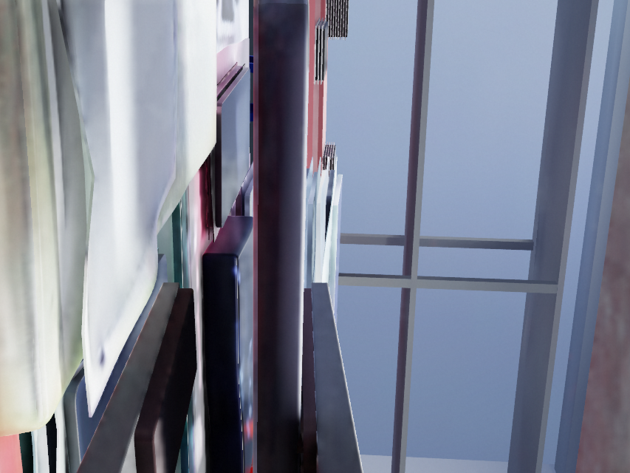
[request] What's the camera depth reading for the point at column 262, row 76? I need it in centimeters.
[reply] approximately 11.6 centimetres
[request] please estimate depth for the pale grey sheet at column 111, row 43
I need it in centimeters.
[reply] approximately 39.8 centimetres
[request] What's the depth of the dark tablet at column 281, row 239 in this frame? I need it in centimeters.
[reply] approximately 12.4 centimetres
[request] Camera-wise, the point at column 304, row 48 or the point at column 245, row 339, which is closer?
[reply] the point at column 304, row 48
